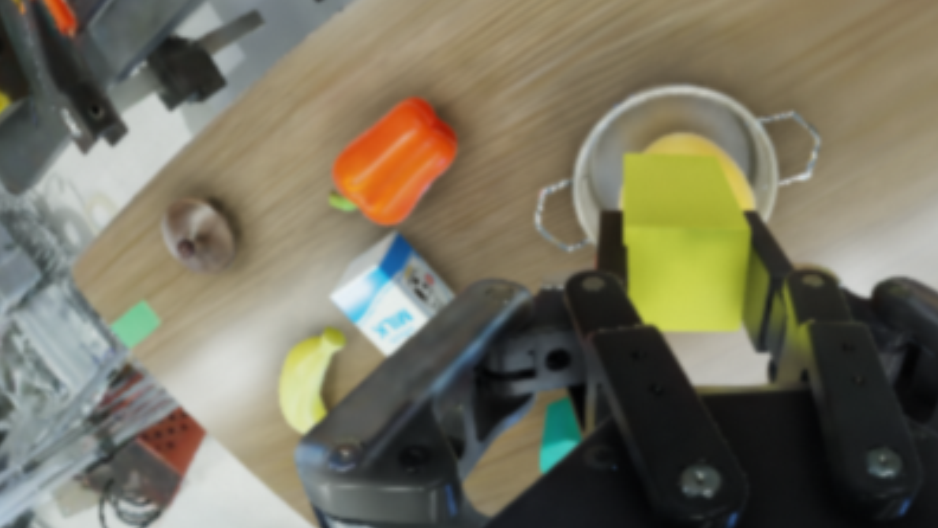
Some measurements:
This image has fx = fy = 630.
> Estimate the sideways and vertical offset of the brown disc from the gripper's line of sight.
(1) 24.8 centimetres to the left, 8.1 centimetres down
(2) 24.8 centimetres to the right, 8.1 centimetres up
(3) 24.8 centimetres to the left, 8.1 centimetres up
(4) 24.8 centimetres to the right, 8.1 centimetres down
1
> camera image wise should i go up or down to be aiming at the yellow banana
(1) down
(2) up
1
> What's the horizontal offset of the bell pepper from the tool tip in this view?
(1) 10.8 centimetres to the right
(2) 10.8 centimetres to the left
2
> Relative to where the hand is now, is the yellow banana left or right?
(1) right
(2) left
2
> Estimate depth: the bell pepper.
(1) 28.6 centimetres
(2) 42.3 centimetres
1
